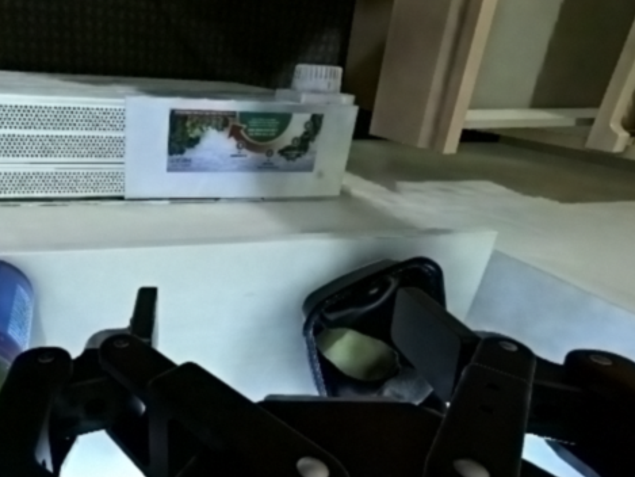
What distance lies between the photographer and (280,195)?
586mm

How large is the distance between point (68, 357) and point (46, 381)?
0.01 m

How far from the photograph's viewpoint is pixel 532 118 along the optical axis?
71.3 centimetres

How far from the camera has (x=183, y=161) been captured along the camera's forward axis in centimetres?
49.1

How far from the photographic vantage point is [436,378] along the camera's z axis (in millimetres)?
148

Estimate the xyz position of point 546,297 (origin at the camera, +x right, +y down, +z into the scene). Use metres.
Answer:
(0.201, 0.058, 0.519)

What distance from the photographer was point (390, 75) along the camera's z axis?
68.1cm

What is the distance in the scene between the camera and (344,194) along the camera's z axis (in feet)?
2.23

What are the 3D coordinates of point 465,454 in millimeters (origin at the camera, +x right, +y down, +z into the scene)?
(21, 36, 82)

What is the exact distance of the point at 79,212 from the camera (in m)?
0.42

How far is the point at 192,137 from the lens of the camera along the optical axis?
48.6 centimetres

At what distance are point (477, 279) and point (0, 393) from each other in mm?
547

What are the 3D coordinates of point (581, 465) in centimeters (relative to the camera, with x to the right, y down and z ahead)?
(5.6, 5.4, 12.9)

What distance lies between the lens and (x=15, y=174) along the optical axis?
390 millimetres

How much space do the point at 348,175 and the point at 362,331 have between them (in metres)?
0.40
